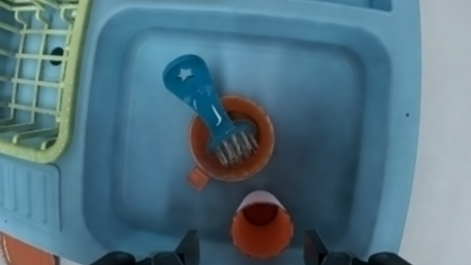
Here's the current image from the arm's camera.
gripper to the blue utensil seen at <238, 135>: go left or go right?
left

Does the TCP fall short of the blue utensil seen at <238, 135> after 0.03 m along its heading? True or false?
True

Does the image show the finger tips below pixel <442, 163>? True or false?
True

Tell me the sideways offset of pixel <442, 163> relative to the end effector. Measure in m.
0.200 right

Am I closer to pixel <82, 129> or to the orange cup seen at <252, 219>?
orange cup seen at <252, 219>

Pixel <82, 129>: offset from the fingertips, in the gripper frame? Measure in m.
0.114 left / 0.064 up / 0.015 forward

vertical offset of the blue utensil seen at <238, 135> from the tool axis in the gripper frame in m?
0.061 up

